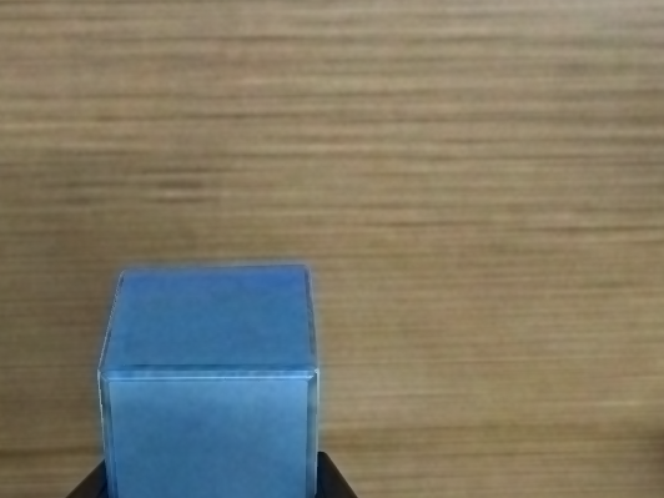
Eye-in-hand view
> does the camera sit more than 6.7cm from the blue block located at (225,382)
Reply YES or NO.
YES.
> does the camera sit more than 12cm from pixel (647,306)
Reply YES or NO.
YES.
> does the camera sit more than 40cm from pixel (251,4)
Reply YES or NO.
NO.
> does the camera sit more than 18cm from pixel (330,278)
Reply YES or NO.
YES.
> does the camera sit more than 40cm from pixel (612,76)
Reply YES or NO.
NO.
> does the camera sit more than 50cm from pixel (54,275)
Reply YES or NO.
NO.
